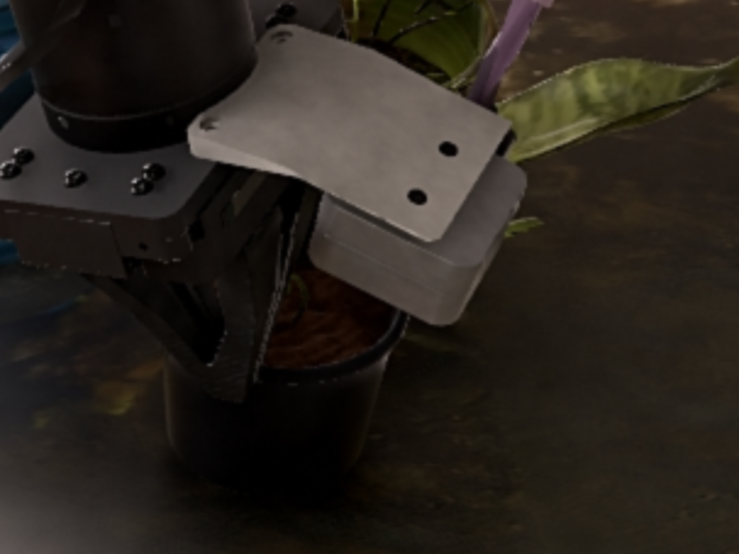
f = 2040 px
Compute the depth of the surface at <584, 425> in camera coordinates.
Approx. 0.665 meters

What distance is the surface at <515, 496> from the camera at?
Approx. 0.638 meters

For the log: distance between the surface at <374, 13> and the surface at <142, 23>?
Approx. 0.294 meters

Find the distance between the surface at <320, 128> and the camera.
Approx. 0.495 meters

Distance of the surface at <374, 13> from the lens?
Approx. 0.769 meters

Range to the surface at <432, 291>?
Approx. 0.489 meters

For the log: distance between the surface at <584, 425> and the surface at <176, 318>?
Approx. 0.161 meters

